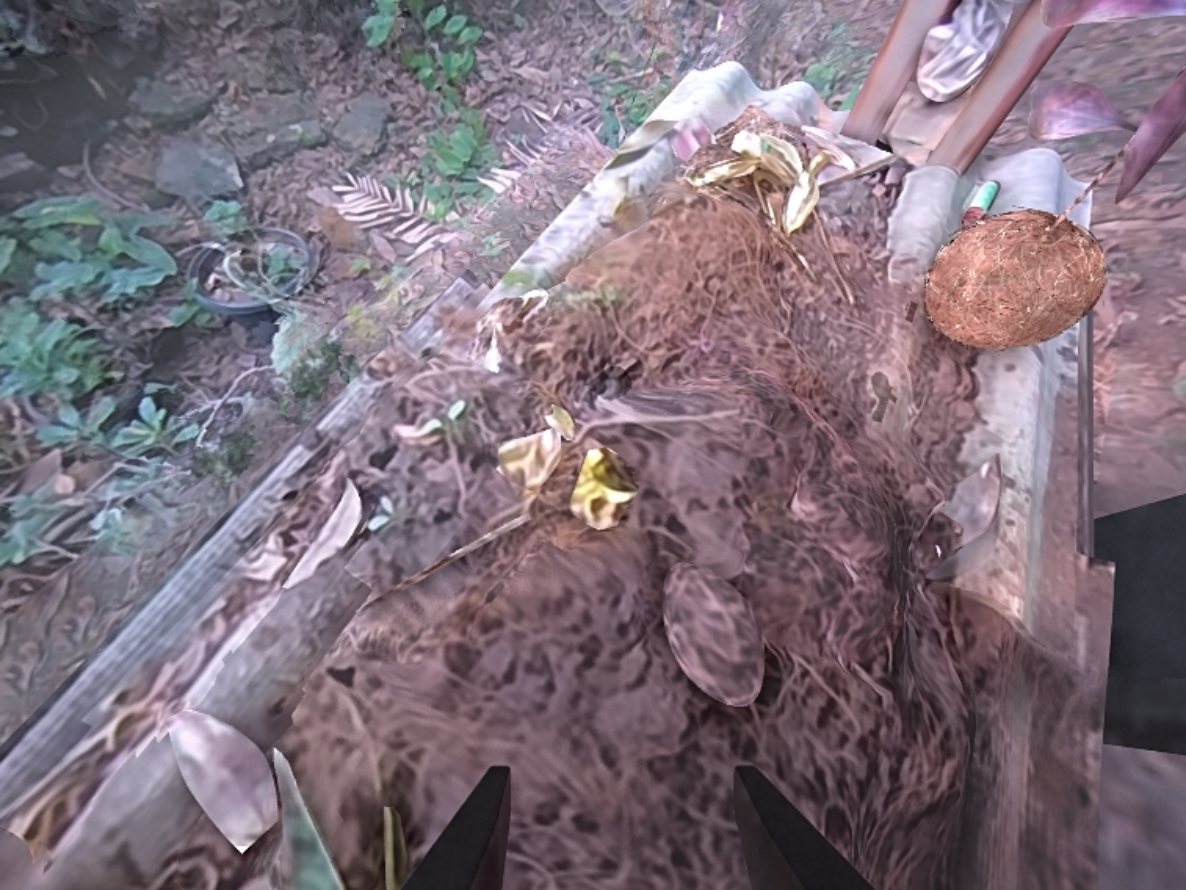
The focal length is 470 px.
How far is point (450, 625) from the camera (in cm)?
19.0
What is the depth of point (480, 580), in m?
0.20
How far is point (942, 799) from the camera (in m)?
0.17
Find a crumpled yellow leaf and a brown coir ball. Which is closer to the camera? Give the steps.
Crumpled yellow leaf: pixel (600, 480), depth ≈ 22.6 cm
Brown coir ball: pixel (1000, 279), depth ≈ 26.7 cm
Comparison: 22.6 < 26.7
Closer to the camera: crumpled yellow leaf
